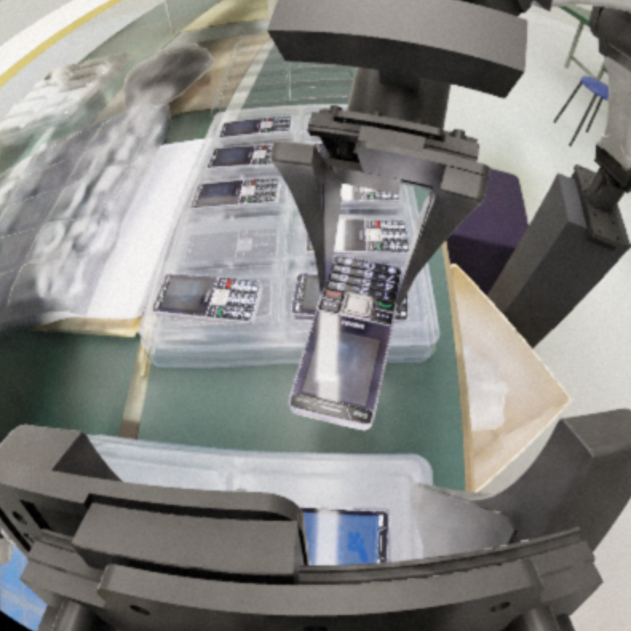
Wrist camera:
Tell me how far into the scene point (x=173, y=412) sits, measured from the camera. -> roughly 37.8 cm
Compute the depth of point (x=585, y=357) in camera coordinates. -> roughly 116.2 cm
Depth to point (x=109, y=395), please. -> roughly 39.4 cm
How much is the distance from point (x=109, y=395) to point (x=353, y=2)? -> roughly 44.5 cm
Can you tell how much farther the camera is from point (x=448, y=190) than from point (x=353, y=2)? -> roughly 4.9 cm
How far is point (x=496, y=242) from me, looking through this camera? -> roughly 96.2 cm
